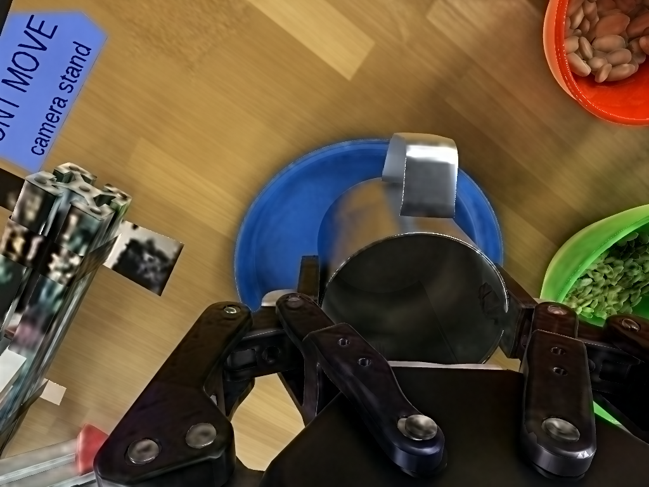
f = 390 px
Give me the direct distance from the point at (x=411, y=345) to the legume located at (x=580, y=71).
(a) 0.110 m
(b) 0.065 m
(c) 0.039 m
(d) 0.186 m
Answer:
d
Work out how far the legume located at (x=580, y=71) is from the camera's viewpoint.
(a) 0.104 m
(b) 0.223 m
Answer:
b
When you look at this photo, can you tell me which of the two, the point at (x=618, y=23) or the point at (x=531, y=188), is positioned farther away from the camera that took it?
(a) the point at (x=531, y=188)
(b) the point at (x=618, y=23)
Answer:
a
